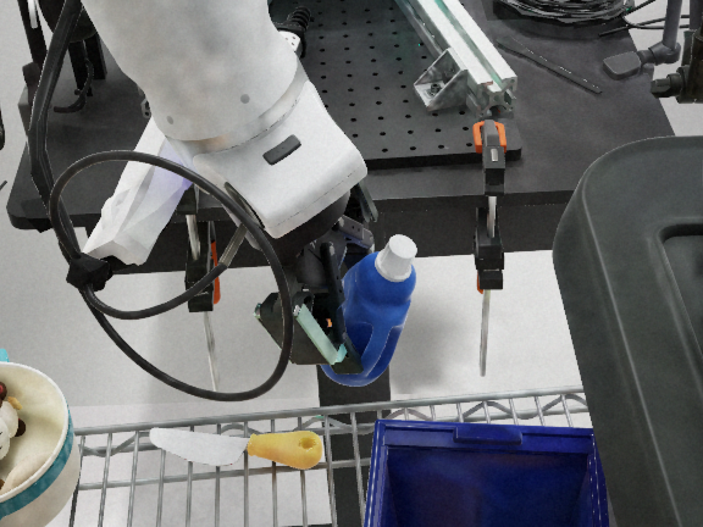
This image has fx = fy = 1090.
**Of the surface at (56, 432) and the surface at (204, 229), which sits deeper in the scene?**
surface at (204, 229)

**What's the distance to the toy knife near (203, 448) from the camera position? (Unit: millimetres) Leave out the unit.**
794

**What distance is there between the toy knife near (203, 448) and the surface at (56, 432)? (Unit: millimetres) Leave out the unit.**
110

**is the surface at (549, 370) behind the surface at (638, 348) depth-wise
Yes or no?**
Yes.

**Please tell me the depth of the surface at (205, 367) as seen from the camera. (Unit: millimetres) Leave out the unit.**
1852

